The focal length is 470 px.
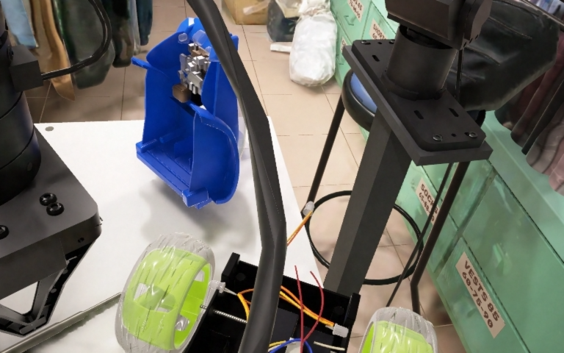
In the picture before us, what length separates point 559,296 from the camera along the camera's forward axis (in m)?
1.01

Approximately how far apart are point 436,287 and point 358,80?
82.6 cm

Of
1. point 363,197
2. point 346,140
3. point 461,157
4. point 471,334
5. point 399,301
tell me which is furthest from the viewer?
point 346,140

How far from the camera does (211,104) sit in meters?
0.29

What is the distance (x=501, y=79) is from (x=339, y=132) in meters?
1.18

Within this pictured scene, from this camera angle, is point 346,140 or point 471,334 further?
point 346,140

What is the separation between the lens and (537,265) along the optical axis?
1.08m

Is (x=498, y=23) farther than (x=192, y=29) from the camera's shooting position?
Yes

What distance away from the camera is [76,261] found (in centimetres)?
21.6

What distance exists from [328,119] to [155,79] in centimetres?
185.6

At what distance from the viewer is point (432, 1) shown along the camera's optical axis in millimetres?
394

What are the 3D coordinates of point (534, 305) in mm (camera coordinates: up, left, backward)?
(-296, -581, -1088)

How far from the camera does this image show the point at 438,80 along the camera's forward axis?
480mm

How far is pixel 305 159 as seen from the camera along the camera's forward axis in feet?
6.33

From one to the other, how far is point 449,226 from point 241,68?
1.43 meters

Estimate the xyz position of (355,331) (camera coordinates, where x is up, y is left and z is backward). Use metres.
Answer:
(-0.453, -0.216, -1.389)

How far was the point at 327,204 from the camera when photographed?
1.76 meters
